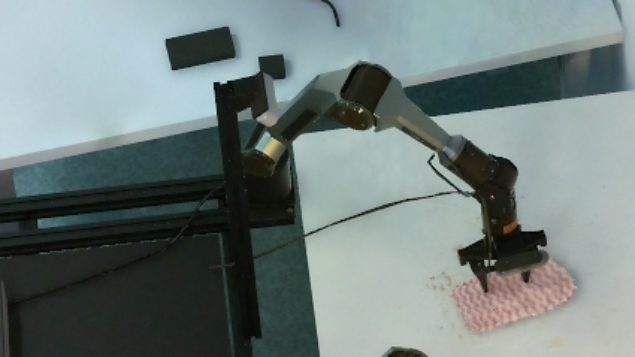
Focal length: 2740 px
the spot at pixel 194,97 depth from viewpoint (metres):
4.76
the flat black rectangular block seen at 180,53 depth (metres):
4.80
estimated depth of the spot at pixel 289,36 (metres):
4.84
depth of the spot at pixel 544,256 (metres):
4.35
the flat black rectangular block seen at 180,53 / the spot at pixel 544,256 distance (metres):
0.83
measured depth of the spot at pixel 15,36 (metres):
4.87
